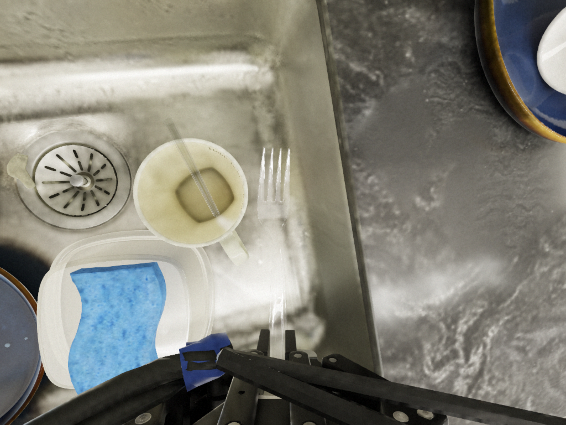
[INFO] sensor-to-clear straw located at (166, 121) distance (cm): 18.4
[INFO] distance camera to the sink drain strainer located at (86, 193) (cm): 31.0
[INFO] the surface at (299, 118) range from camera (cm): 29.0
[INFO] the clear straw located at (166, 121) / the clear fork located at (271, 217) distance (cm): 10.4
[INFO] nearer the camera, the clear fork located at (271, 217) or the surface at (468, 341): clear fork located at (271, 217)
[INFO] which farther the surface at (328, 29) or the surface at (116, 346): surface at (116, 346)
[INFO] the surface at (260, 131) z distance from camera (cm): 32.8
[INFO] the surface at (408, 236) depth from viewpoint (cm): 21.8
